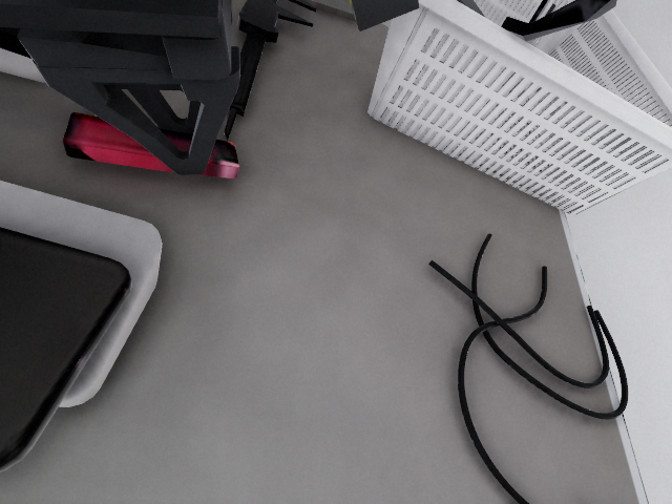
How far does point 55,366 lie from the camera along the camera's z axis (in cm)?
11.2

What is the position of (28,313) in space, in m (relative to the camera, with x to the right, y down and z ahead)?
(-0.098, 0.020, 0.118)

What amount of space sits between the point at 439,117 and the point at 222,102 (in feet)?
0.687

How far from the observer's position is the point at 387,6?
13.5 cm

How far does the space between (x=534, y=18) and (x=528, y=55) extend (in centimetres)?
2.3

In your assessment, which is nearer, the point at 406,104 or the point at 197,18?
the point at 197,18

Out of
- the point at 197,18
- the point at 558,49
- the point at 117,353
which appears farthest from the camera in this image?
the point at 558,49

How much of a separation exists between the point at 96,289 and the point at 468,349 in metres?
0.186

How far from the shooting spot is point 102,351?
0.132 metres

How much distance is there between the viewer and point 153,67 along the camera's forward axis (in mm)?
129

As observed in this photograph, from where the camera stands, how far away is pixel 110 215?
161 millimetres

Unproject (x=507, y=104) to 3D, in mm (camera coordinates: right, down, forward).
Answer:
(133, -114, 274)

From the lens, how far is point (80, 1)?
99mm

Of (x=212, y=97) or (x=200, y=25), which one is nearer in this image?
(x=200, y=25)

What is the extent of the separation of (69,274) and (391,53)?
0.819 feet

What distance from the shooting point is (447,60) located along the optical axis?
257mm

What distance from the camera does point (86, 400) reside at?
5.33 inches
